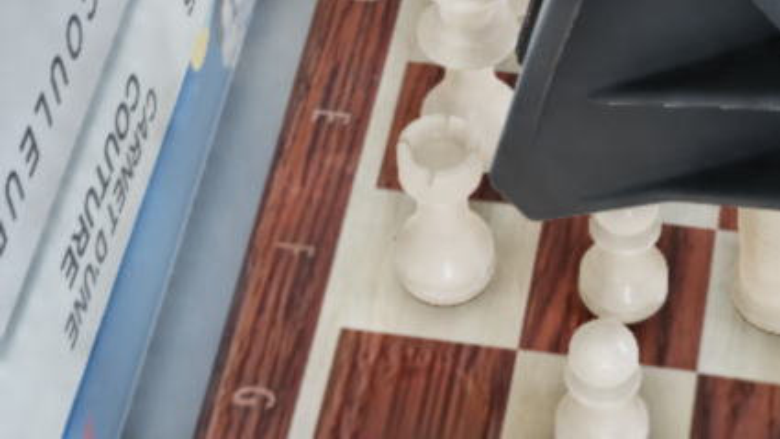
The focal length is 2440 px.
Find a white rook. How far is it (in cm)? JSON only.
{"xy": [434, 256], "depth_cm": 40.8}
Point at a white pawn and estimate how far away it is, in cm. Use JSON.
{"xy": [595, 373], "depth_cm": 37.4}
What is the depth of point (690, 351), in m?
0.407
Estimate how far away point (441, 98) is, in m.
0.429
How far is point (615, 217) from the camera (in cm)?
39.3
